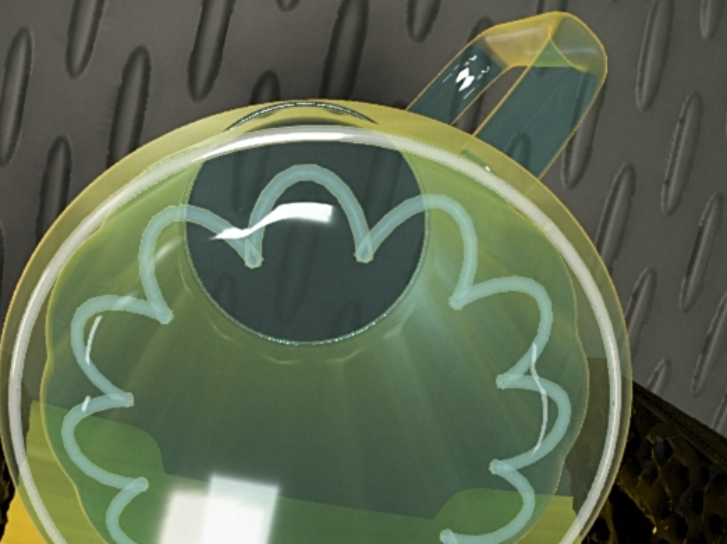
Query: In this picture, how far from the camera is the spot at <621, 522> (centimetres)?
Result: 8.5
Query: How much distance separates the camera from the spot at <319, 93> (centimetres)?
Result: 18.9
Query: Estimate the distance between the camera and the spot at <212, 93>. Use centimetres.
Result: 18.6
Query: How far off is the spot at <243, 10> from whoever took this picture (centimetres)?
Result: 18.0
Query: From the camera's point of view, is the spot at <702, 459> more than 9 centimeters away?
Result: no
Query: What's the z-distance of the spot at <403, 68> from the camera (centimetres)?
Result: 18.9
